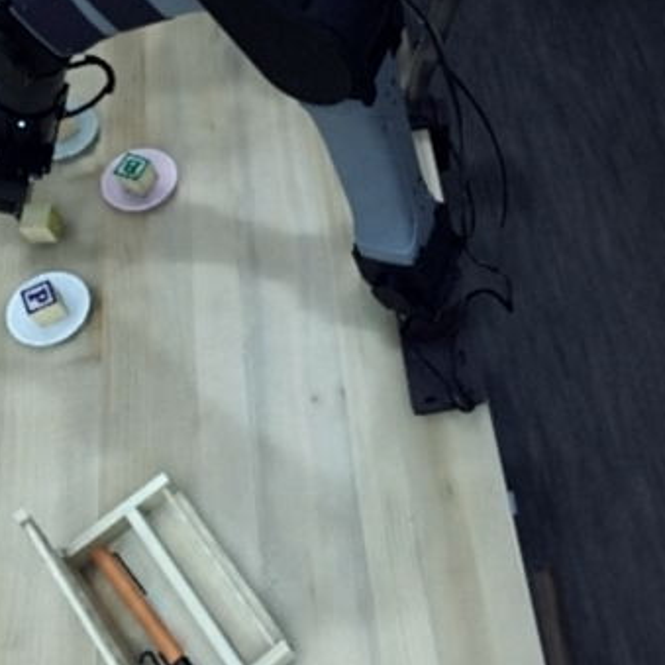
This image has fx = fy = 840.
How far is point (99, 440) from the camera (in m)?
0.771
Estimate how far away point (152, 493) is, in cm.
70.3
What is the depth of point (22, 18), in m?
0.562
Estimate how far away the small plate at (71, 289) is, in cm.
78.1
